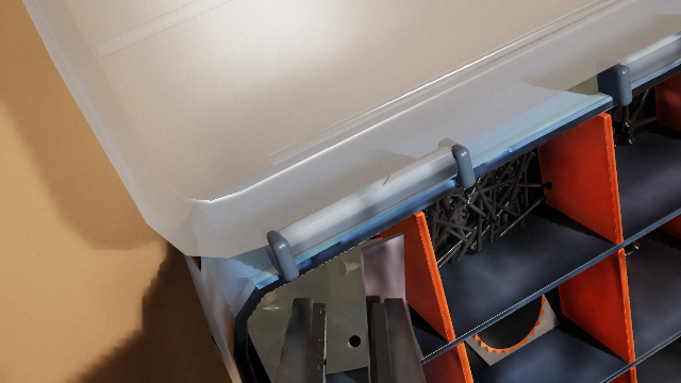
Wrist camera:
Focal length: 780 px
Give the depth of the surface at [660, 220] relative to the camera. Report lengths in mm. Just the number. 233
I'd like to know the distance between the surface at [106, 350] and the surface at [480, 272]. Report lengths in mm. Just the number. 113
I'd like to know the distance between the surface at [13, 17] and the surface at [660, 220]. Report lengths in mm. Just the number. 187
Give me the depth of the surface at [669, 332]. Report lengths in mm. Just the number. 259
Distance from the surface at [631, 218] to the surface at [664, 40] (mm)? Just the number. 57
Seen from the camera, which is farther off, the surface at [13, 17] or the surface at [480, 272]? surface at [480, 272]
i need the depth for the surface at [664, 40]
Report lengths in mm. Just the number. 205
